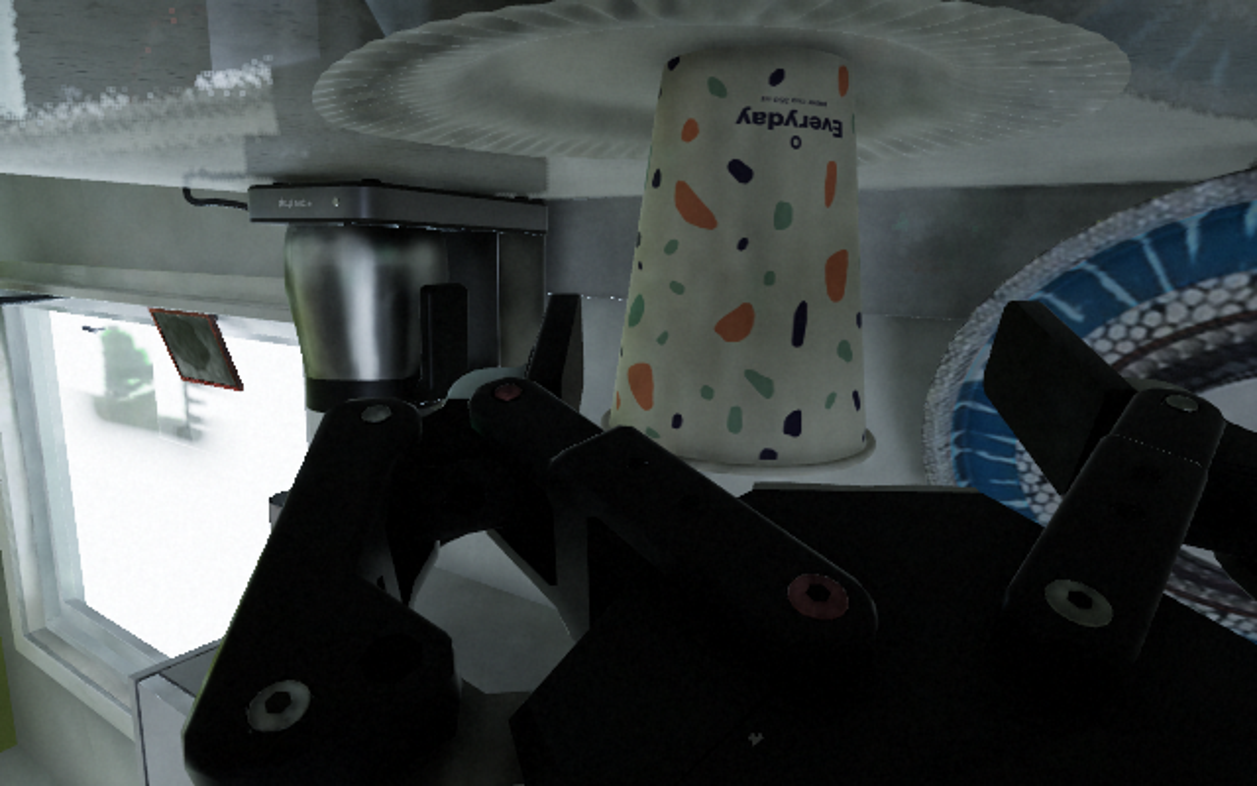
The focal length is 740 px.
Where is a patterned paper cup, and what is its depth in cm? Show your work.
Position in the image: (753, 242)
Endpoints: (738, 45), (738, 475)
Size in the image = 475 − 45 = 430 px
Actual size ≈ 11.5 cm
Distance = focal length × actual size ÷ size in the image = 740 × 11.5 ÷ 430 = 19.8 cm
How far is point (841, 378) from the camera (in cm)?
21.1
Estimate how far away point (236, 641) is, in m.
0.072
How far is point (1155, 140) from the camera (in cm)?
34.9
